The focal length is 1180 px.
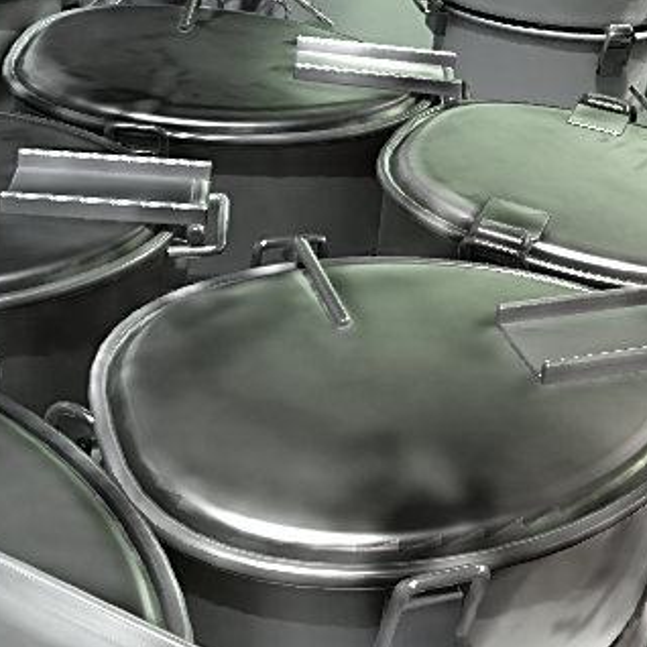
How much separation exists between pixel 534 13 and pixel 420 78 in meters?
0.306

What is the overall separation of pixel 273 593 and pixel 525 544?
0.054 m

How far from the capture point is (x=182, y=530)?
253mm

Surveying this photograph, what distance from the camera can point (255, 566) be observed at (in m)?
0.247

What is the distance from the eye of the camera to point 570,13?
712 mm

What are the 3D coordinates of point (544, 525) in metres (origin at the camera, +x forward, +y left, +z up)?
(0.264, -0.048, -0.043)

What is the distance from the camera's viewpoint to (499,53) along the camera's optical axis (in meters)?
0.738

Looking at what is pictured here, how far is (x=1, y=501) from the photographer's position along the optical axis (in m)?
0.251

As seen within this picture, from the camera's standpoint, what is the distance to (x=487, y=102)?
0.451 meters

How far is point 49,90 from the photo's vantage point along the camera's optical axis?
0.416 meters

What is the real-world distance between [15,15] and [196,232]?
220 mm

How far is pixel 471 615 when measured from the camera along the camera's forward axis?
25.7 centimetres

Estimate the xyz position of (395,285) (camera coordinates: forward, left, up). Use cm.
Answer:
(33.0, -2.0, 1.1)

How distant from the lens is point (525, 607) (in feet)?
0.900

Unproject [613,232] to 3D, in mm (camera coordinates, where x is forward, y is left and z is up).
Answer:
(367, -91, 28)
